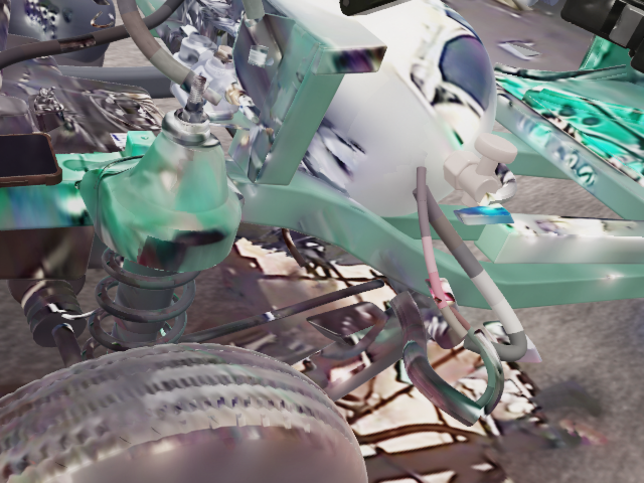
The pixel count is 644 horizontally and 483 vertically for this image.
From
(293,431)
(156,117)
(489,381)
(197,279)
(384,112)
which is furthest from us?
(197,279)

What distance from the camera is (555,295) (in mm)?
1071

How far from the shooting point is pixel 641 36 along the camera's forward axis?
1.129 ft

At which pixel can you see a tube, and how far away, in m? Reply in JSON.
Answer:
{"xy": [471, 265], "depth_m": 0.791}

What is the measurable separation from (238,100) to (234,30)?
0.103 m

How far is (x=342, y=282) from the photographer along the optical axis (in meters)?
1.536

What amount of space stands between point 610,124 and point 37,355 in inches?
51.95

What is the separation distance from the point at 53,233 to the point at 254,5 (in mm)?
364

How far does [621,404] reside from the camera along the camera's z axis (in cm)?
147.1

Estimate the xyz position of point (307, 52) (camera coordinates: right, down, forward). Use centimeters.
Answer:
(-1.3, -16.2, 64.1)

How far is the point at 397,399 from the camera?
1280 mm

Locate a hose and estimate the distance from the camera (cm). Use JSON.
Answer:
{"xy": [142, 42], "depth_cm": 59.7}

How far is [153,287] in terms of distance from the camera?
1.975 ft

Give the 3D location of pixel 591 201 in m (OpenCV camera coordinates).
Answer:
(0.806, -0.119, 2.234)

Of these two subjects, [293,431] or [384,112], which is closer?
[293,431]

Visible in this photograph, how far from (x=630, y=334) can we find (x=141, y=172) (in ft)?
4.668

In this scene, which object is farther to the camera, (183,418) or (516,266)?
(516,266)

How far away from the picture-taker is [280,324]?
1.341 meters

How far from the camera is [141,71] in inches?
58.07
